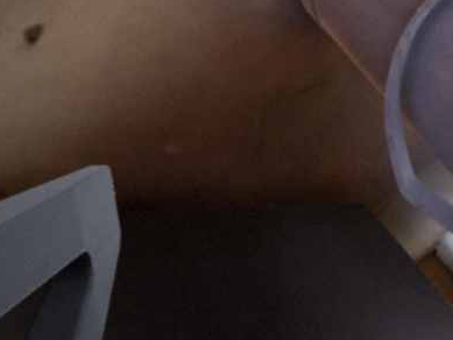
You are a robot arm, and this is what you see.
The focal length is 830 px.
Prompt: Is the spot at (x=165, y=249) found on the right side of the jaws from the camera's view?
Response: no

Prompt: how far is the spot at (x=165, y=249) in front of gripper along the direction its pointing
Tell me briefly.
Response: Looks like 0.322 m.

